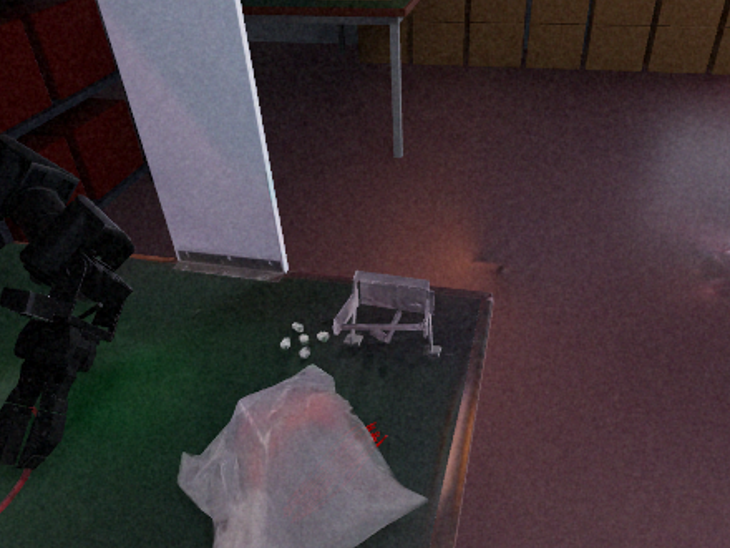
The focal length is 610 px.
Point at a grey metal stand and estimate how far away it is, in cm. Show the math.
Position in the image: (392, 293)
Endpoints: (386, 342), (395, 275)
Size in pixels = sqrt((395 - 386)^2 + (342 - 275)^2) = 68 px
True size: about 10.1 cm
Distance from the camera = focal length * true size / size in pixels = 610 * 10.1 / 68 = 90.6 cm
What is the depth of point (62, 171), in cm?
102.5
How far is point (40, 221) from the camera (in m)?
0.894
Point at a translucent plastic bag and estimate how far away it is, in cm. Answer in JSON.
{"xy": [339, 487], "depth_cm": 71.3}
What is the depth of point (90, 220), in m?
0.869
